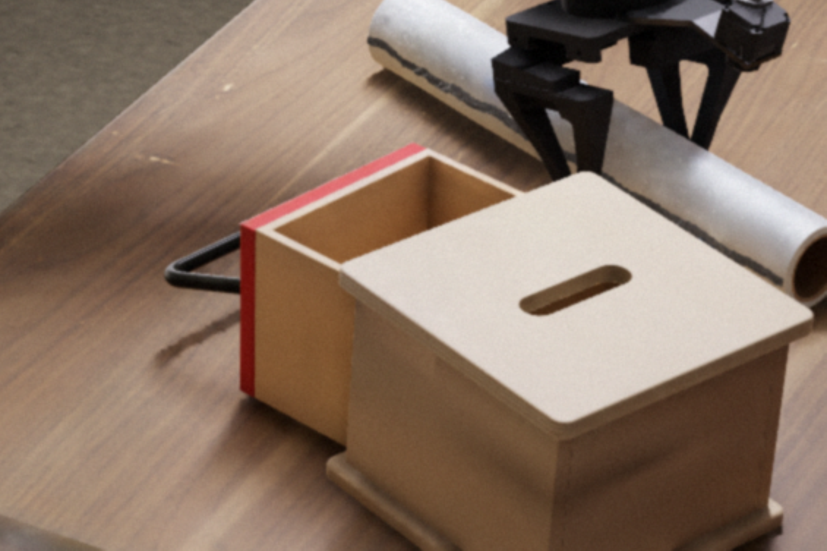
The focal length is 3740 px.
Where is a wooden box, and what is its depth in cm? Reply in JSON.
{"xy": [450, 424], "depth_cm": 160.4}
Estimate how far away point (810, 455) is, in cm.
171.6
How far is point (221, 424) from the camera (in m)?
1.712
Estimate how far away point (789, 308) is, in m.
1.615
